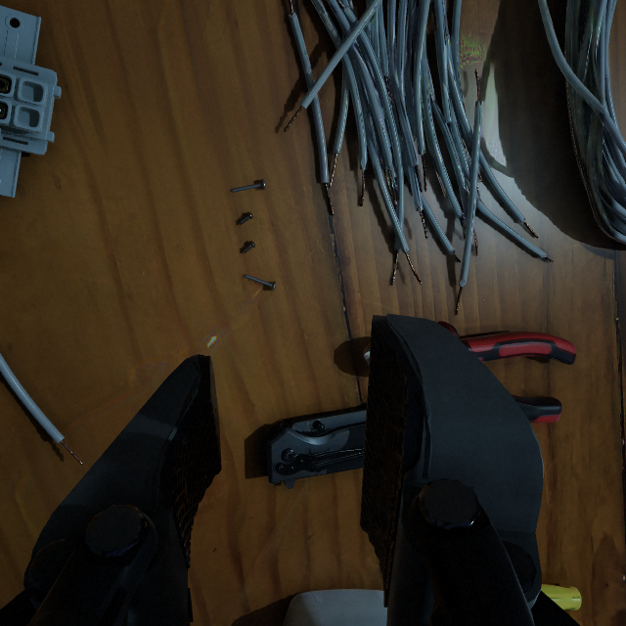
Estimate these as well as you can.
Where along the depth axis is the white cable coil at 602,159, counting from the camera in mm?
345 mm.
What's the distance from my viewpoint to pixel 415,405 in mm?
87 mm.
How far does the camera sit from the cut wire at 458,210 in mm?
355 mm.
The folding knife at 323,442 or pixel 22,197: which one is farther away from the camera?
The folding knife at 323,442.
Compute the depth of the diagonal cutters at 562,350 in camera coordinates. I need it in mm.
388 mm.
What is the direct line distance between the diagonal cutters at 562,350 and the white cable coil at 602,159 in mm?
120 mm.
